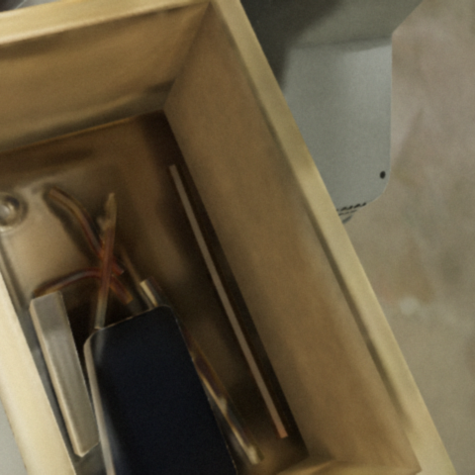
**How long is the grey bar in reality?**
5.5 cm

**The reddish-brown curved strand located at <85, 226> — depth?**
25.7 cm

